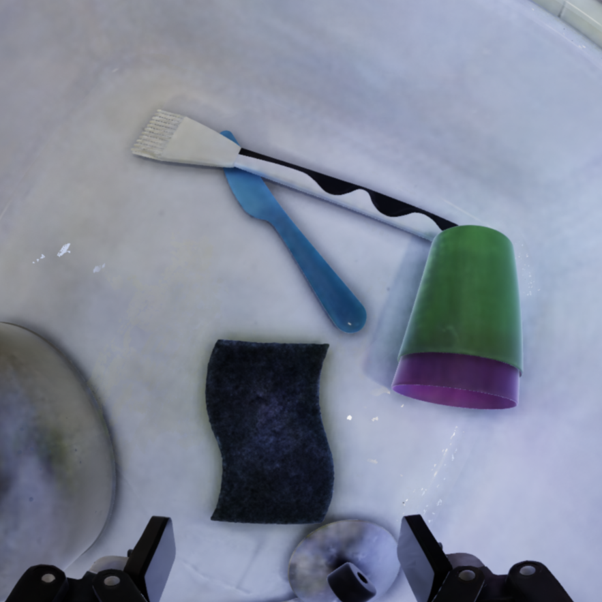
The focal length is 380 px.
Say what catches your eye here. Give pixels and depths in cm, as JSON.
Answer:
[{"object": "steel teapot lid", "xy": [365, 565], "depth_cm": 20.6}, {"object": "blue plastic knife", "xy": [348, 304], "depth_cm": 24.0}, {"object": "purple cup", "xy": [474, 383], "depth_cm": 17.1}]

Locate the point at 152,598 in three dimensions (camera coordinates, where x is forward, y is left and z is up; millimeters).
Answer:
(91, 45, -99)

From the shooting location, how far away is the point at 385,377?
0.800 feet

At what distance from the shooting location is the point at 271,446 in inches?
8.38

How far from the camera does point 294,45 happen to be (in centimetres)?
21.5

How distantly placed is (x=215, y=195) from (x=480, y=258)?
18.0cm

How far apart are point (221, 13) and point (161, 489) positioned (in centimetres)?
33.0

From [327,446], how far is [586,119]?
0.25 meters

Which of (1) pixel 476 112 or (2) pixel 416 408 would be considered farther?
(2) pixel 416 408

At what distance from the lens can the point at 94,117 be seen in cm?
25.8

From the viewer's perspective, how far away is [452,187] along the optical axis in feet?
0.87

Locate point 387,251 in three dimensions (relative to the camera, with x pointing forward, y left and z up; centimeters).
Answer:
(25.9, -6.1, 3.3)

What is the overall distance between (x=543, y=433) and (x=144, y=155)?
32.6 cm

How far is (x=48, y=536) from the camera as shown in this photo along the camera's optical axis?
5.29 inches

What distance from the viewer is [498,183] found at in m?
0.24

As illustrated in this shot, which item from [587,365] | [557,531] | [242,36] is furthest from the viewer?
[242,36]

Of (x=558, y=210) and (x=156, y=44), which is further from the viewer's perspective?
(x=156, y=44)

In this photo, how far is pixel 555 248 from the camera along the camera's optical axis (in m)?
0.24
